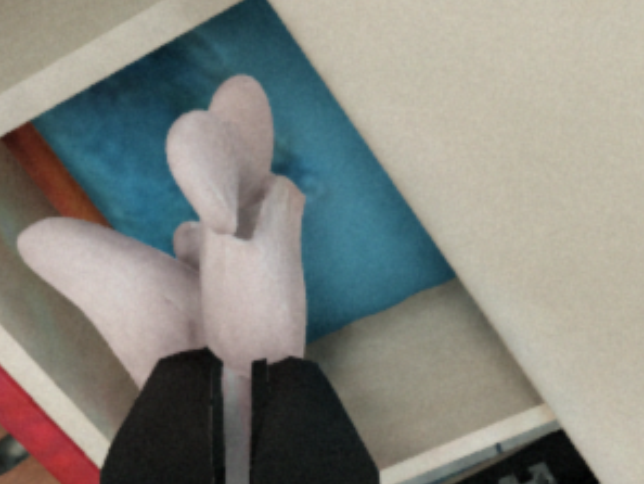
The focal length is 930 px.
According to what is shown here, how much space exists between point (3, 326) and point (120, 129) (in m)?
0.05

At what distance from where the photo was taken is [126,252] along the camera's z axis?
0.15 meters

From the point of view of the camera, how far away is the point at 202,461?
0.409 ft

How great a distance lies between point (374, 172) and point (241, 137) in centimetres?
5.7

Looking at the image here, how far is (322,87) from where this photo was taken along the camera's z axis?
0.18 meters

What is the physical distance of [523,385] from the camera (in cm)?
19.1

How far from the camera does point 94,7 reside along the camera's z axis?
0.14 meters

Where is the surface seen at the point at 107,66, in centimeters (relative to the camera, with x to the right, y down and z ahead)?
(-3.1, -2.6, 13.2)

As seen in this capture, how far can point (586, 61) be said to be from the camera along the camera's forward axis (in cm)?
12.3

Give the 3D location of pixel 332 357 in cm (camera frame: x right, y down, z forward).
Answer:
(0.2, 2.6, 22.1)

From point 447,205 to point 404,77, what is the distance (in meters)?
0.02

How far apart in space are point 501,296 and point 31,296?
0.09 metres

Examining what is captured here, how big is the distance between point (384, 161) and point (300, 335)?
4.2cm

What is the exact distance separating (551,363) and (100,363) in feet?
0.29

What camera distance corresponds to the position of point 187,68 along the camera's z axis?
7.15 inches

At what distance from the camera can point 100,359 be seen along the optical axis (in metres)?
0.19

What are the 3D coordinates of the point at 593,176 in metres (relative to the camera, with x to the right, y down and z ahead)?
(0.037, -0.009, 0.134)

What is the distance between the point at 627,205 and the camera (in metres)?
0.14
